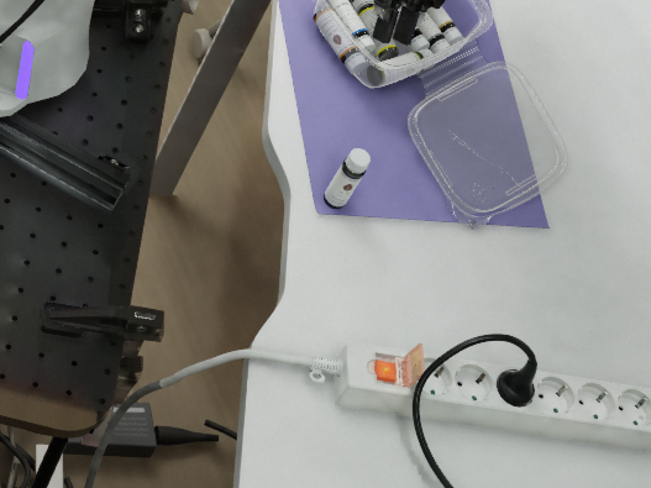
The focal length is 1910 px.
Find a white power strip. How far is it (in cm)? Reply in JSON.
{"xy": [633, 421], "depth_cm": 183.8}
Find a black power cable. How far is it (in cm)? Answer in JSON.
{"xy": [486, 339], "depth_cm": 173.9}
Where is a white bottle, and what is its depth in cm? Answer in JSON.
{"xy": [350, 182], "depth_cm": 187.9}
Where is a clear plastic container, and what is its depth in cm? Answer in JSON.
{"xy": [461, 113], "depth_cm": 200.6}
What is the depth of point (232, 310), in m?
2.700
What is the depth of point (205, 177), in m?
2.831
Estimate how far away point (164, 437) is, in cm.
251.4
